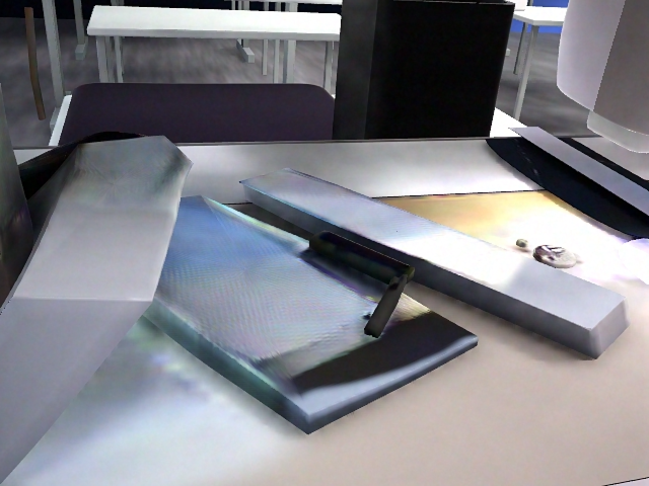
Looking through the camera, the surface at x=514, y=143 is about 39.5 cm away.
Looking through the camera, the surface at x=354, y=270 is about 23.6 cm away.
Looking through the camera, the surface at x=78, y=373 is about 13.3 cm away.
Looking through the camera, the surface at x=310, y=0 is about 120.2 cm away.
